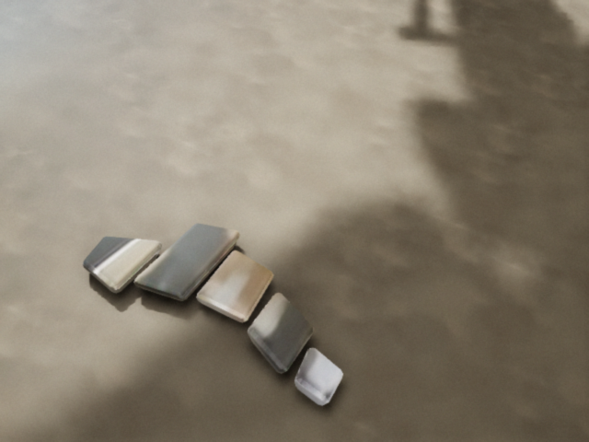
(1) Distance of point 271,302 from the lens, in millimetres? Don't use digits.
Solution: one hundred ninety-five millimetres
(2) Report the point-to-point distance between point 294,359 and point 201,242. (Unit: millimetres) Don't use digits.
Solution: fifty-five millimetres
(3) In this image, is point 306,390 over 400 millimetres away from the camera?
Solution: no
(4) What depth does the camera see point 253,302 at, in millimetres? Don't use digits.
Solution: one hundred ninety-seven millimetres
(5) Give the depth of point 294,359 relative to the camera. (Unit: millimetres) Don't use digits.
Solution: one hundred eighty-six millimetres
